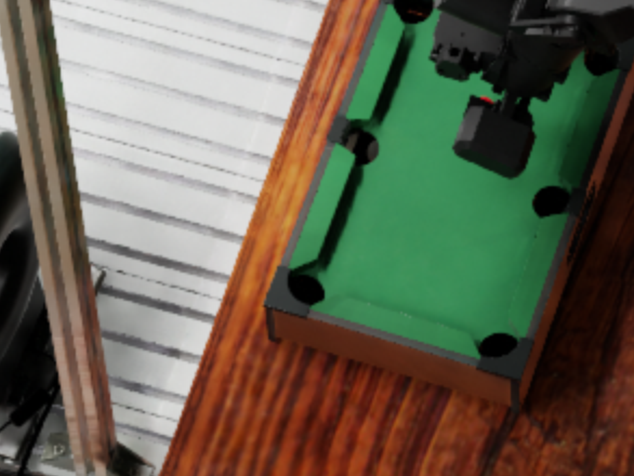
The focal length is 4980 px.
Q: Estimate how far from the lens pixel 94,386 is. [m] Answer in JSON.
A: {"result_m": 4.07}
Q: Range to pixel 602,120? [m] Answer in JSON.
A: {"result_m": 4.30}
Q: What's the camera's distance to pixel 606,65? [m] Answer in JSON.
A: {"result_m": 4.37}
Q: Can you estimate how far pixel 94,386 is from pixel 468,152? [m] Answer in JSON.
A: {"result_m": 0.38}
